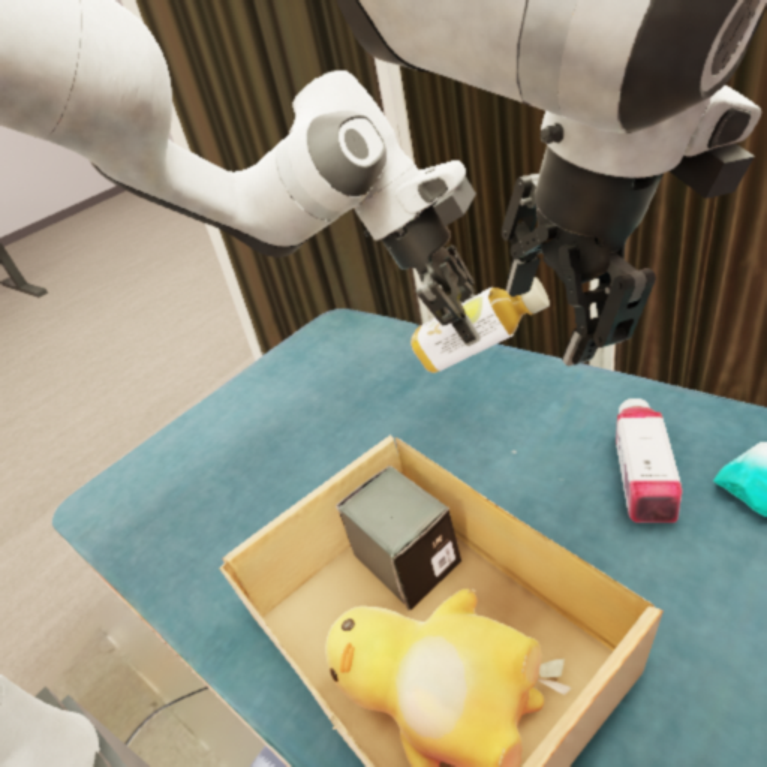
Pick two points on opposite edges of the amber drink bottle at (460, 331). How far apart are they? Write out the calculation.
Real span: about 15.2 cm
Endpoints: (416, 354), (522, 301)
Span in pixels = sqrt((522 - 416)^2 + (354 - 301)^2) = 119 px
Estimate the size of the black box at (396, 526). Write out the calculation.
Real span: about 14.7 cm
Endpoints: (358, 487), (445, 576)
Span in pixels = sqrt((445 - 358)^2 + (576 - 487)^2) = 124 px
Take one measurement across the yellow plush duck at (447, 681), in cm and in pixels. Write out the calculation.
Real span: about 18.4 cm
Endpoints: (353, 608), (521, 738)
Span in pixels = sqrt((521 - 353)^2 + (738 - 608)^2) = 212 px
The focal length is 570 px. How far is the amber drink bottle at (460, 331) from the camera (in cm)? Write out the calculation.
Distance = focal length * real span / span in pixels = 570 * 15.2 / 119 = 72.8 cm
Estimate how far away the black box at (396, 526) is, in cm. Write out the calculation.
Distance = focal length * real span / span in pixels = 570 * 14.7 / 124 = 67.6 cm
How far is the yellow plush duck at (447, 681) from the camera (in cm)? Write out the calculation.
Distance = focal length * real span / span in pixels = 570 * 18.4 / 212 = 49.5 cm
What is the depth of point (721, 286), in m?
1.059
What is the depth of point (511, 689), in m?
0.483
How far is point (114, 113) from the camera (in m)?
0.408
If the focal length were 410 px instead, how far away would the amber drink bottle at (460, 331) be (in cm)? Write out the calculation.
Distance = focal length * real span / span in pixels = 410 * 15.2 / 119 = 52.4 cm
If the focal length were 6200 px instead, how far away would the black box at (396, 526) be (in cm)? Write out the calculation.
Distance = focal length * real span / span in pixels = 6200 * 14.7 / 124 = 735.0 cm
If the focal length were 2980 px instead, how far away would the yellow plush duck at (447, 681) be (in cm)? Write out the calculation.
Distance = focal length * real span / span in pixels = 2980 * 18.4 / 212 = 258.6 cm
